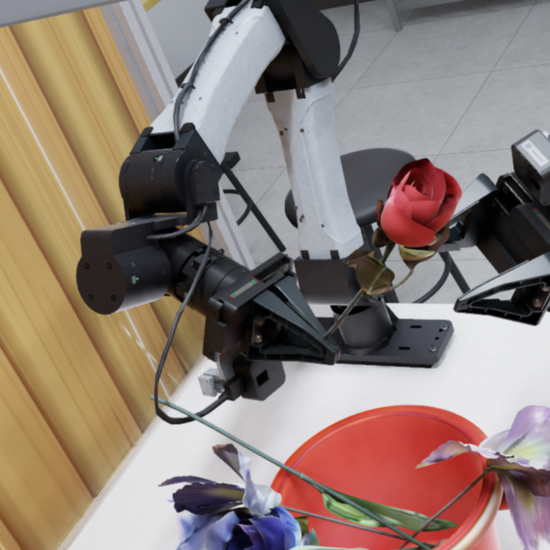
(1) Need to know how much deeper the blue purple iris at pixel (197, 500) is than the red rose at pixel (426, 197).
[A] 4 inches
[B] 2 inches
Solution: [A] 4 inches
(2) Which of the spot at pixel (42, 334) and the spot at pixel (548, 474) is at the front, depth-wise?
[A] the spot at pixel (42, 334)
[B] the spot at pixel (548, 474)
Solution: [B] the spot at pixel (548, 474)
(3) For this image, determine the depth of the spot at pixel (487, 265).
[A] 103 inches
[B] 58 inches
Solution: [A] 103 inches
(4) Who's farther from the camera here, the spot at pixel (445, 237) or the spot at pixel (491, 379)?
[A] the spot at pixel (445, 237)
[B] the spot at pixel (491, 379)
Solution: [B] the spot at pixel (491, 379)
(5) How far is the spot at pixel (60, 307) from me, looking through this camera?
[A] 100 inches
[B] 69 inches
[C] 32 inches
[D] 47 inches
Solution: [D] 47 inches
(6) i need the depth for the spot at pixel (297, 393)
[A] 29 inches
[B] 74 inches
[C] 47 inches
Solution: [C] 47 inches
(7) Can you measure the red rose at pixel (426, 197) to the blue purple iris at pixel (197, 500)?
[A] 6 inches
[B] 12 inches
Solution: [B] 12 inches
